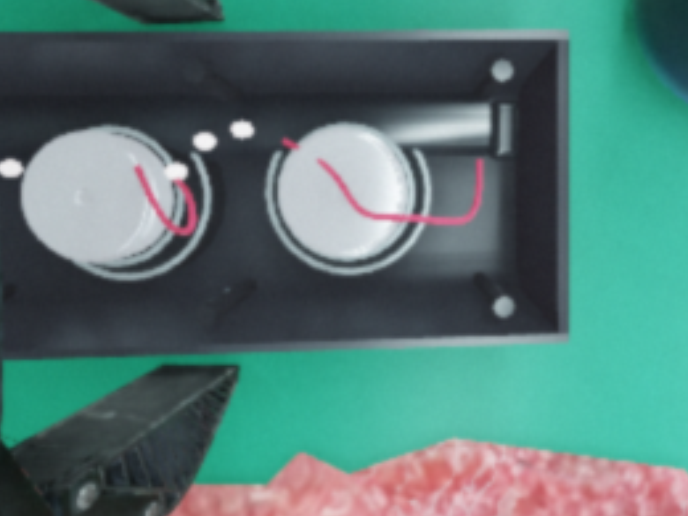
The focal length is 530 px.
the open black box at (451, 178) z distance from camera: 20.5cm
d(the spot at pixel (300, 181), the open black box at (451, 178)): 6.6cm
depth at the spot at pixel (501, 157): 19.7cm
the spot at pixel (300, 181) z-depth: 17.3cm
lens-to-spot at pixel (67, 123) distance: 20.0cm
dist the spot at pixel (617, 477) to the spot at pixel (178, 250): 20.0cm
